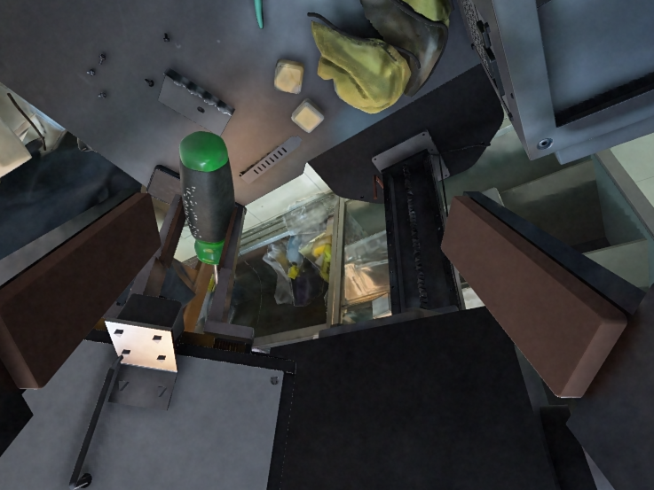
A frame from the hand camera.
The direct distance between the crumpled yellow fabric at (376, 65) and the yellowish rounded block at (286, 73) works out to 4.3 inches.
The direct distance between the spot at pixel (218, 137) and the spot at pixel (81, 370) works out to 5.4 inches.
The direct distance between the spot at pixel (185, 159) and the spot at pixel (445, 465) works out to 13.0 inches.
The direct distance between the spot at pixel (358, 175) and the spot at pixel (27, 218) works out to 34.0 inches.
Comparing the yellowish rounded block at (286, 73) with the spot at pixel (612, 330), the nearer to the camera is the spot at pixel (612, 330).
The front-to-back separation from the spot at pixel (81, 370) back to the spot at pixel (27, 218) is 19.1 inches.
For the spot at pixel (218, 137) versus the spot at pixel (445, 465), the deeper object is the spot at pixel (445, 465).
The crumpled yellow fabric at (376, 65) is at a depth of 13.3 inches.
